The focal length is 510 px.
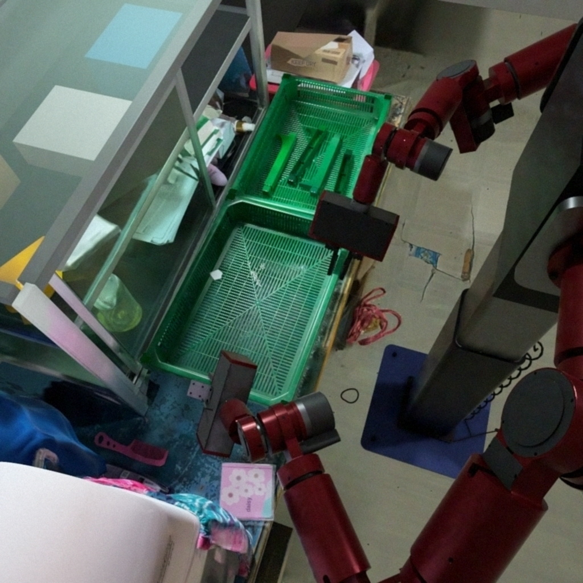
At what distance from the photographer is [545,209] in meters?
0.657

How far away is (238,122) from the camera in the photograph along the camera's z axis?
1298 mm

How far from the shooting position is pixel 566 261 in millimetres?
632

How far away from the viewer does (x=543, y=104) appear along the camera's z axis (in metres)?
0.853

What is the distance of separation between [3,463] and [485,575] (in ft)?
1.581

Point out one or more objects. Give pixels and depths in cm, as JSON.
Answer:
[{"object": "patterned fabric", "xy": [208, 512], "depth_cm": 64.3}, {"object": "green tray", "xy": [312, 329], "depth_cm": 95.6}, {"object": "brown cardboard box", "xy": [300, 60], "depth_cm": 133.4}, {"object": "bright green bar", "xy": [277, 171], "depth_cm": 124.1}, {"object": "pink picture case", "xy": [249, 484], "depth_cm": 102.4}]

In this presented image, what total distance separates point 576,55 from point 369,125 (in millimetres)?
652

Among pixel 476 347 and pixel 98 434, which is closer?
pixel 98 434

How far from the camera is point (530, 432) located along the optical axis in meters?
0.503

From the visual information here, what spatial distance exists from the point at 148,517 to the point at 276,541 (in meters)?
1.139

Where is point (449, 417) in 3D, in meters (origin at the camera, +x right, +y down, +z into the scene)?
(0.502, 0.401, 1.620)

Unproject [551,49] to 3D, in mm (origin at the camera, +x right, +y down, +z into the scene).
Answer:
(475, -442, 929)

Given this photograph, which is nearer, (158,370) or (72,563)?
(72,563)

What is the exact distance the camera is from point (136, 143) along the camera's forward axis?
2.647ft

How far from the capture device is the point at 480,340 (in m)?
1.127

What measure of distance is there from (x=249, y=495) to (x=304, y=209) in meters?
0.613

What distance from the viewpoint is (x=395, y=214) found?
0.941m

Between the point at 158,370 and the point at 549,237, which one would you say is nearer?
the point at 549,237
